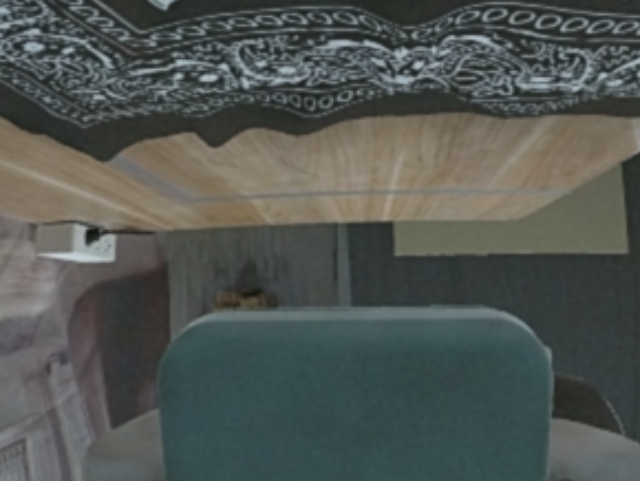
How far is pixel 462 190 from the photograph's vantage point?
624 millimetres

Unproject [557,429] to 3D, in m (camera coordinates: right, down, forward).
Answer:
(0.093, 0.073, 0.189)

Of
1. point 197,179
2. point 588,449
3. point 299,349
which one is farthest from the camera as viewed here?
point 197,179

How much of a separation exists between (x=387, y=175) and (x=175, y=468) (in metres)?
0.482

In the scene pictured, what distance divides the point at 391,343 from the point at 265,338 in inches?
0.85

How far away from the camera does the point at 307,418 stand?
0.297 feet

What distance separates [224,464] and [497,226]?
6.443 ft

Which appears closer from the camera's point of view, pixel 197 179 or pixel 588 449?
pixel 588 449

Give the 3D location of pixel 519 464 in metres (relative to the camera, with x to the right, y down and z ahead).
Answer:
(0.035, 0.039, 0.086)

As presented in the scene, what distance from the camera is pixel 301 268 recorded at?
6.770 feet

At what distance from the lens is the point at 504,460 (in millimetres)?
86

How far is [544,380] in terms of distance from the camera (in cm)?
8.7

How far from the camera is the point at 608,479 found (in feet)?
0.471

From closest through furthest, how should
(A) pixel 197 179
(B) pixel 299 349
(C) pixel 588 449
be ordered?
1. (B) pixel 299 349
2. (C) pixel 588 449
3. (A) pixel 197 179

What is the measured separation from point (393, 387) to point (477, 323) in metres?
0.018

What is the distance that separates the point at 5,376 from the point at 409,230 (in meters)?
1.568

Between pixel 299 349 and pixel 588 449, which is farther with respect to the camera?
pixel 588 449

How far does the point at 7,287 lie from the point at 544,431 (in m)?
0.715

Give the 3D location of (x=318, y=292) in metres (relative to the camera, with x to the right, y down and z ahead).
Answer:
(-0.004, 0.195, 2.047)

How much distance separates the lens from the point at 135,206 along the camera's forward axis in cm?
66.6

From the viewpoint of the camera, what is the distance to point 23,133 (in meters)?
0.364

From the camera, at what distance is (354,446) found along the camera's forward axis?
0.089 meters
